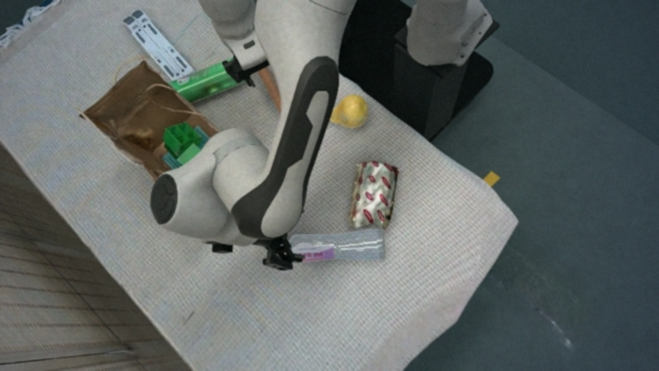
**which one is more distant the white folded laptop stand near (168, 49) or the clear bottle near (365, 245)**
the white folded laptop stand

**Give me the direct distance from the point at (482, 40) to the clear bottle near (365, 245). Measure in inches.**
23.5 in

**how far away is the brown paper bag near (148, 117) from the camera in this shot
Measure in inches.**
41.8 in

**Depth reading at the yellow pear near (352, 115)? Measure in inches.**
40.5 in

**Find the depth of the point at (445, 85). Measure in inches.**
47.8 in

